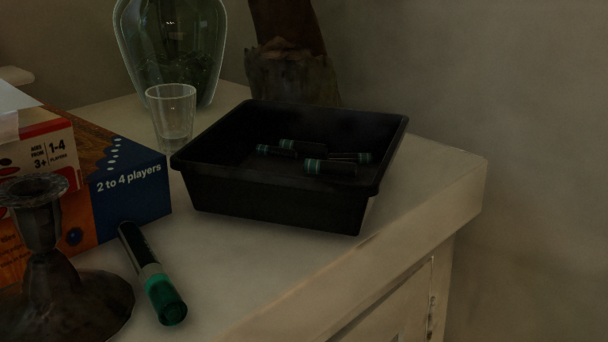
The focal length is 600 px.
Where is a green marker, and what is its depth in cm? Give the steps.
Position in the image: (145, 257)
Endpoints: (129, 258), (150, 246)
Span in pixels = √((150 − 129)² + (258 − 246)²) = 24 px
Actual span ≈ 1.7 cm
Distance = focal length × actual span ÷ span in pixels = 600 × 1.7 ÷ 24 = 42.5 cm
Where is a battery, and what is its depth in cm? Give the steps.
Position in the image: (333, 165)
Endpoints: (303, 165), (356, 170)
Span in pixels = √((356 − 303)² + (170 − 165)²) = 53 px
Actual span ≈ 5.0 cm
Distance = focal length × actual span ÷ span in pixels = 600 × 5.0 ÷ 53 = 56.6 cm
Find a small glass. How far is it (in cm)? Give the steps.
Position in the image: (169, 125)
Endpoints: (170, 83), (170, 153)
Span in pixels = 153 − 83 = 70 px
Actual span ≈ 7.4 cm
Distance = focal length × actual span ÷ span in pixels = 600 × 7.4 ÷ 70 = 63.4 cm
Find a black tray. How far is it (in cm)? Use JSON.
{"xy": [271, 180], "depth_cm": 45.3}
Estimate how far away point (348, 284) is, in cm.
46.6
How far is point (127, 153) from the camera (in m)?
0.483
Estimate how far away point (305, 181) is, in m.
0.444
